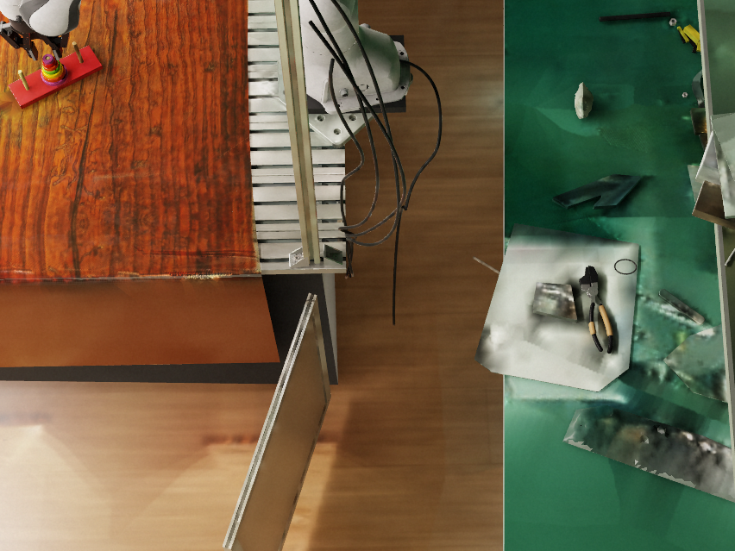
From where this photo was taken, how far away is the mottled grey strip at (643,436) (meters)? Roughly is fine. Reply in plain English. Close to 2.2 meters.
depth from camera for the surface at (530,122)
Use meters. Roughly is fine. Reply in plain English. About 2.5 meters from the camera.
the surface at (654,321) or the surface at (84,373) nearer to camera
Reply in plain English. The nearer one is the surface at (654,321).
depth from camera for the paper sheet at (581,366)
Use meters. Roughly is fine. Reply in plain English. That's 2.3 meters.
